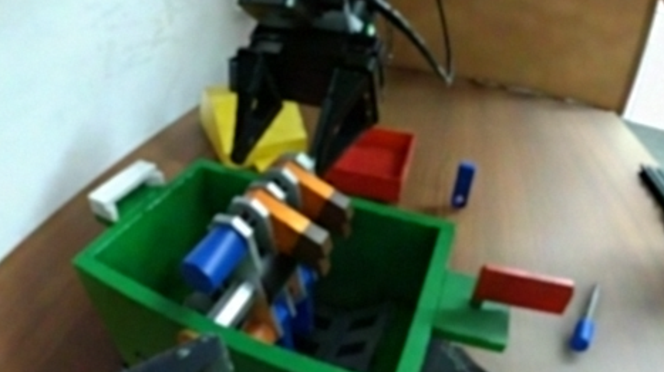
the spot at pixel x=277, y=46 left/right of gripper	Left.
the orange bar located at x=304, y=233 left/right of gripper	Left.
the spot at pixel x=277, y=46 along-axis distance ahead of gripper	23.5 cm.
